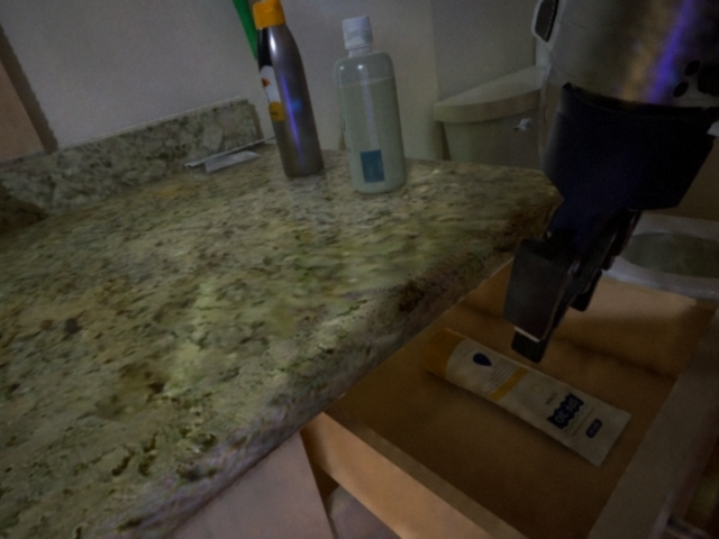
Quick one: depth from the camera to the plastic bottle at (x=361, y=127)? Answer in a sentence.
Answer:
From the lens, the plastic bottle at (x=361, y=127) is about 0.436 metres away.
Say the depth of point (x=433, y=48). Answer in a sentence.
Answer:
The camera sees point (x=433, y=48) at a depth of 1.078 metres.
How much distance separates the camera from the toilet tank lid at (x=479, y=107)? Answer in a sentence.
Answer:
In this image, the depth of the toilet tank lid at (x=479, y=107) is roughly 0.996 metres.
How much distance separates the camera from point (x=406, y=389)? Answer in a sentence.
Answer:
The distance between the lens and point (x=406, y=389) is 0.420 metres.
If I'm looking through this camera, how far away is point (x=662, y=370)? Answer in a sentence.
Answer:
The range from the camera to point (x=662, y=370) is 0.385 metres.
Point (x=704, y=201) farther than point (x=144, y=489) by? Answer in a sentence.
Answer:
Taking point (x=144, y=489) as the reference, point (x=704, y=201) is farther away by 1.167 metres.
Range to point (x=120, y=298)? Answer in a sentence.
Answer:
Measured from the camera, point (x=120, y=298) is 0.361 metres away.
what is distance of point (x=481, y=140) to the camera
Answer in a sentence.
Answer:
Point (x=481, y=140) is at a depth of 1.055 metres.
